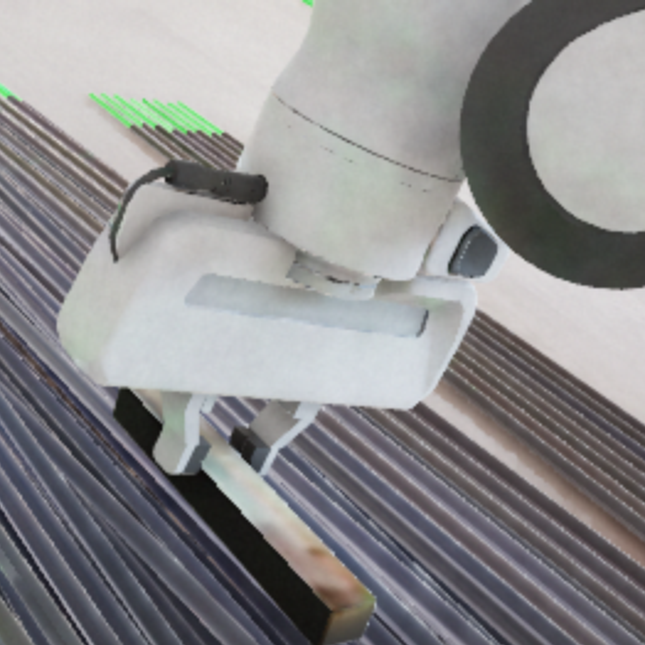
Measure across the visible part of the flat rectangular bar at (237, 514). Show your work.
Actual span: about 3.1 cm
Opposite edges: (216, 533), (268, 487)
Apparent span = sqrt((268 - 216)^2 + (533 - 487)^2) = 69 px
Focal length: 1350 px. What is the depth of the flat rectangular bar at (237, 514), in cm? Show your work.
Distance = focal length * actual span / apparent span = 1350 * 3.1 / 69 = 60.7 cm
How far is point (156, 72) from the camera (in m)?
1.407
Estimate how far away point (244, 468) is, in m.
0.601
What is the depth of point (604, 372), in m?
1.050
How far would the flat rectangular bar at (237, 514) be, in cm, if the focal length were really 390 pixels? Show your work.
Distance = focal length * actual span / apparent span = 390 * 3.1 / 69 = 17.5 cm
